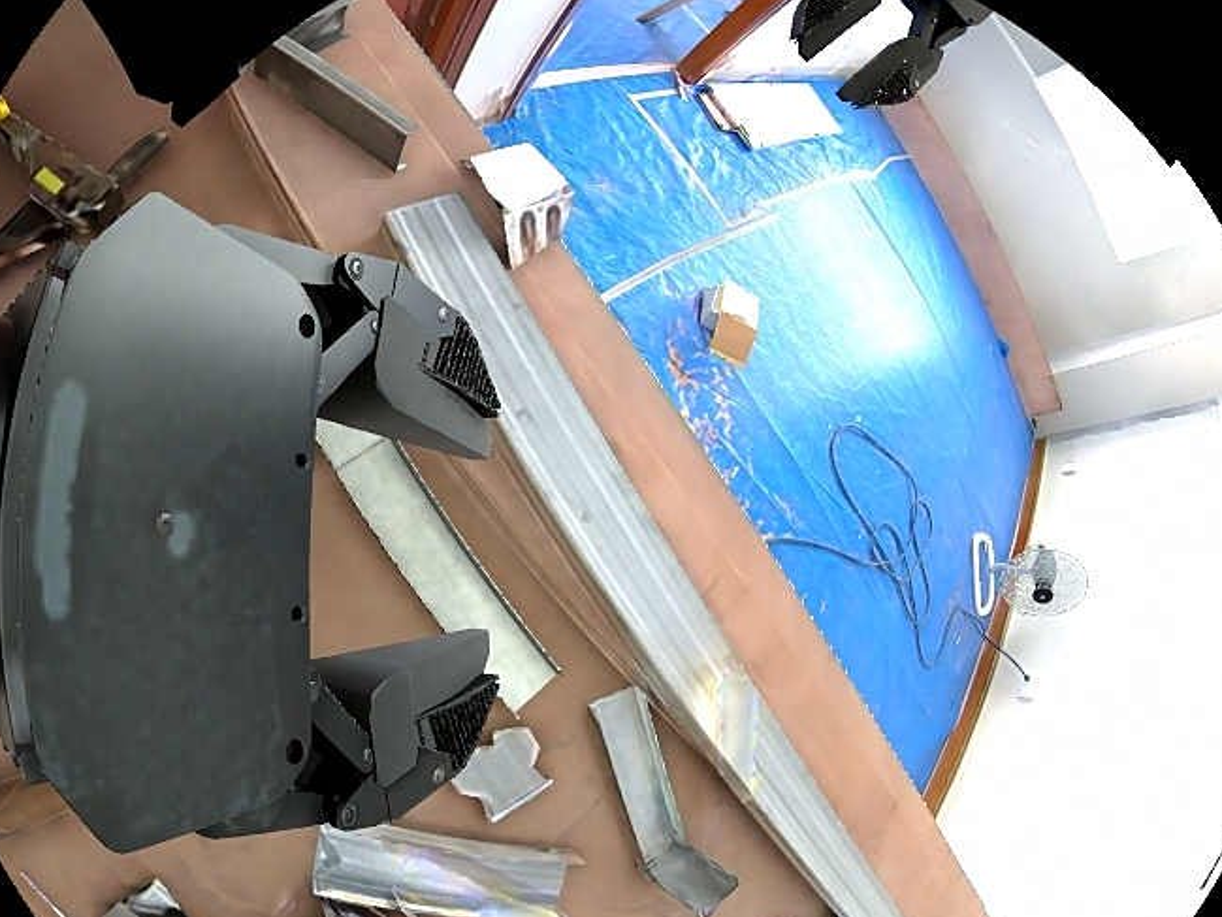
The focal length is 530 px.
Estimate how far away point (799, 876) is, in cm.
36.7
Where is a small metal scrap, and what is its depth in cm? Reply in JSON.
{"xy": [488, 774], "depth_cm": 24.2}
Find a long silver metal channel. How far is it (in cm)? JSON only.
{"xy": [439, 255], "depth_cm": 23.9}
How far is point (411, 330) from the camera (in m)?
0.121
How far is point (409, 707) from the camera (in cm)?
11.2
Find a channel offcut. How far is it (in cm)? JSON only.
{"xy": [354, 859], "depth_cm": 19.3}
